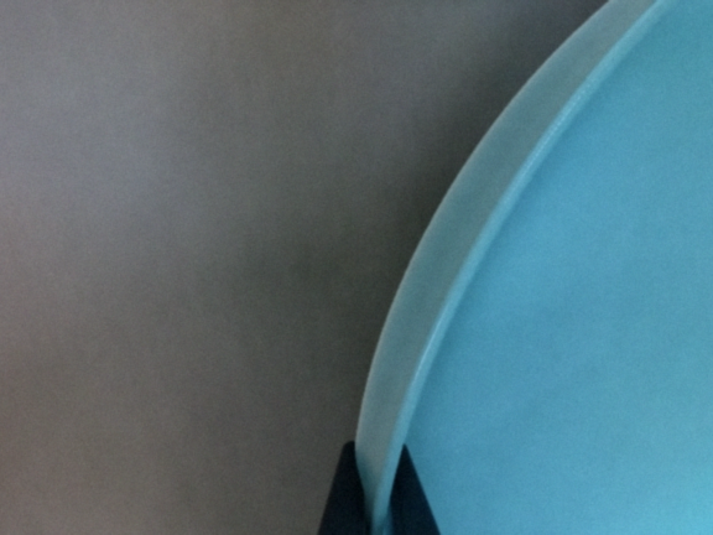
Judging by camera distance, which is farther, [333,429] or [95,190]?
[333,429]

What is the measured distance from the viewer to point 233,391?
12.3 cm

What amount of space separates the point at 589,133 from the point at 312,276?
0.063 m

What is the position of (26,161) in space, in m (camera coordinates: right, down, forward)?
(-0.058, -0.019, 0.092)

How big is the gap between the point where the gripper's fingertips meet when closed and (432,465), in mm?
18

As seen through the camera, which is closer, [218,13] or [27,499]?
[218,13]

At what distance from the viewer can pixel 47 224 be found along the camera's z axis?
0.319ft

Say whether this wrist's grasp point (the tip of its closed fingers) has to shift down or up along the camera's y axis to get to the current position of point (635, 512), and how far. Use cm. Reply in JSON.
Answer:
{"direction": "down", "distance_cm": 3.0}

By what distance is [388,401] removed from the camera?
0.213 ft

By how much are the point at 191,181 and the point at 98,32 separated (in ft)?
0.095

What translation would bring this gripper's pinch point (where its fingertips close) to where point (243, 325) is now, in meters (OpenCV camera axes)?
(-0.028, -0.018, 0.036)

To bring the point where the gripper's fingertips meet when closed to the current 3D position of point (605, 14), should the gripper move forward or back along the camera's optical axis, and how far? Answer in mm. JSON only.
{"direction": "back", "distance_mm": 17}

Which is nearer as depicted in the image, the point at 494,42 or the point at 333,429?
the point at 494,42

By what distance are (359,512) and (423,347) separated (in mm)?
24

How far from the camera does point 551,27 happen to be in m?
0.117

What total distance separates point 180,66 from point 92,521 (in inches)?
4.10

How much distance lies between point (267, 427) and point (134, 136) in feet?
0.244

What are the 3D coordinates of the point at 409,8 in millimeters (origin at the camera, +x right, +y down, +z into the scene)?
(10, -51, 105)

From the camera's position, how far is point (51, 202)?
0.096 m

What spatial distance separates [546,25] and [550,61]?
2.31 inches

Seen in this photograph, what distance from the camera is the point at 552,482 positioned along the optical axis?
0.371 feet

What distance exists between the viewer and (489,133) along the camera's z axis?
0.069 metres

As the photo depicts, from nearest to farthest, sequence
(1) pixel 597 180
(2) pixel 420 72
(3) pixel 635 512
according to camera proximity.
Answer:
(1) pixel 597 180, (2) pixel 420 72, (3) pixel 635 512

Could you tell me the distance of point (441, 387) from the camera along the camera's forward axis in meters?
0.089

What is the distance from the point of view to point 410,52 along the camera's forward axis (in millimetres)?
108

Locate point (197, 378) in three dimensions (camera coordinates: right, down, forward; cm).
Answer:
(-3.6, 2.5, 11.9)

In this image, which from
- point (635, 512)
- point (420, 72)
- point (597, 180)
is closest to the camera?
point (597, 180)
